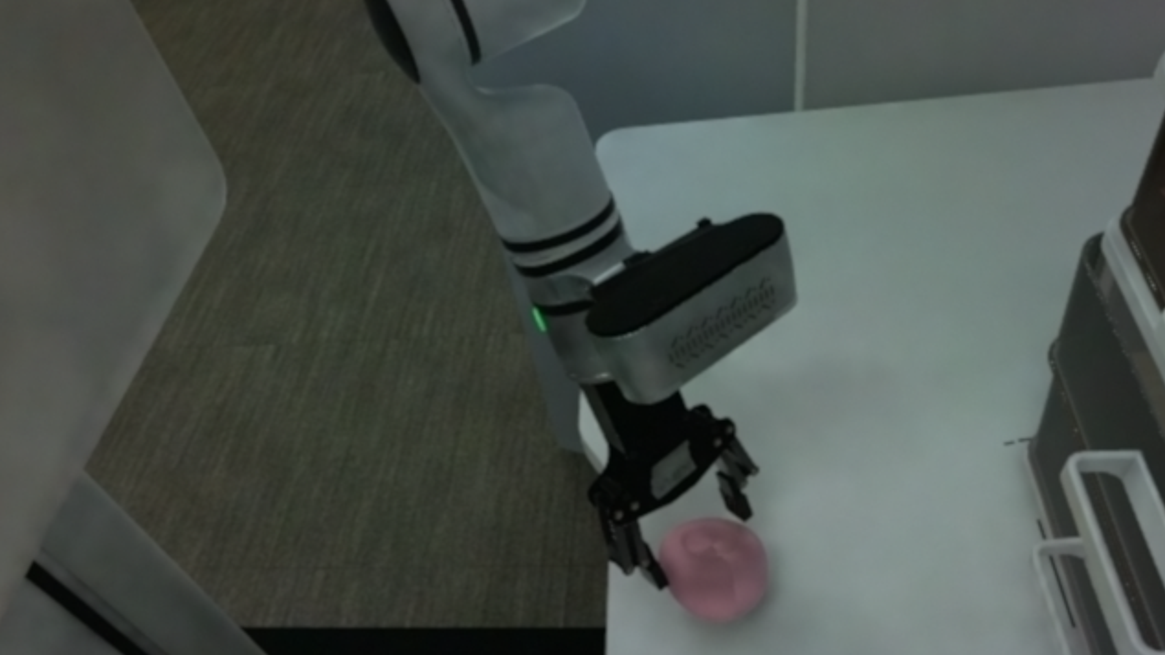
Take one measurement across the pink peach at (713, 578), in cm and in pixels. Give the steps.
Physical span ≈ 6.5 cm
Edge pixels: (713, 517), (713, 621)
Apparent span = 621 − 517 = 104 px
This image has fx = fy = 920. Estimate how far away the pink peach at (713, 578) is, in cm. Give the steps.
Depth = focal length × physical span ÷ apparent span = 920 × 6.5 ÷ 104 = 57.5 cm
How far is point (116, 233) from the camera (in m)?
0.31
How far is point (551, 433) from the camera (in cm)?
161.1
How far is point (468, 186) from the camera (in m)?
2.12
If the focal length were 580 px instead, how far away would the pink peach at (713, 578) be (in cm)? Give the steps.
Depth = focal length × physical span ÷ apparent span = 580 × 6.5 ÷ 104 = 36.2 cm
